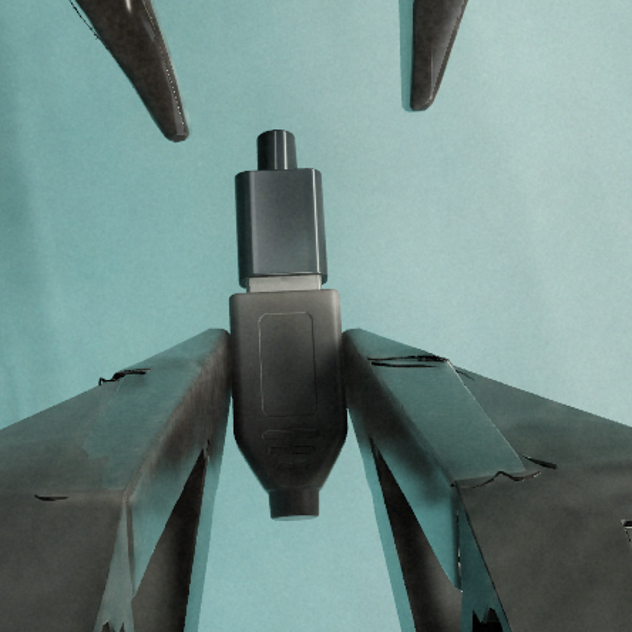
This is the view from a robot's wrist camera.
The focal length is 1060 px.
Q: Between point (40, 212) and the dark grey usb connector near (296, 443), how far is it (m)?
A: 0.109
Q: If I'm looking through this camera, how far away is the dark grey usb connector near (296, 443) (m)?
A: 0.158
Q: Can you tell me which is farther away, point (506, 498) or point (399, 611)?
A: point (399, 611)
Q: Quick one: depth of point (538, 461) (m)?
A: 0.097
